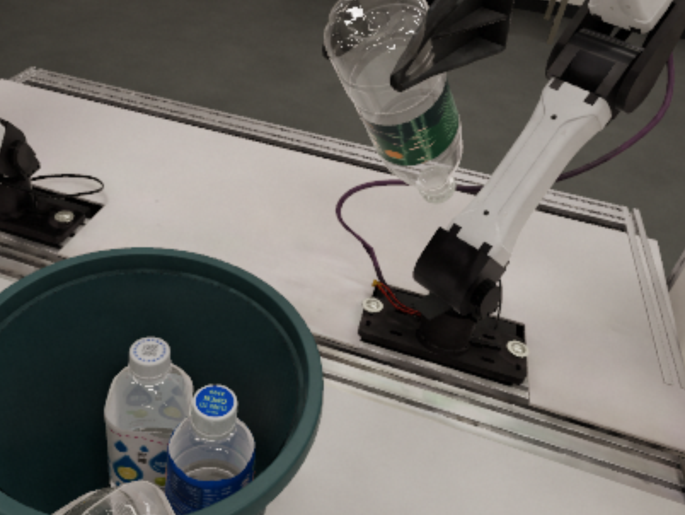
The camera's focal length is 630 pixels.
the clear plastic bottle seen at (379,17) distance from lens ... 38 cm
measured depth of pixel (677,493) ... 71 cm
pixel (152,439) camera depth ... 46 cm
viewer distance to pixel (345,439) ... 67 cm
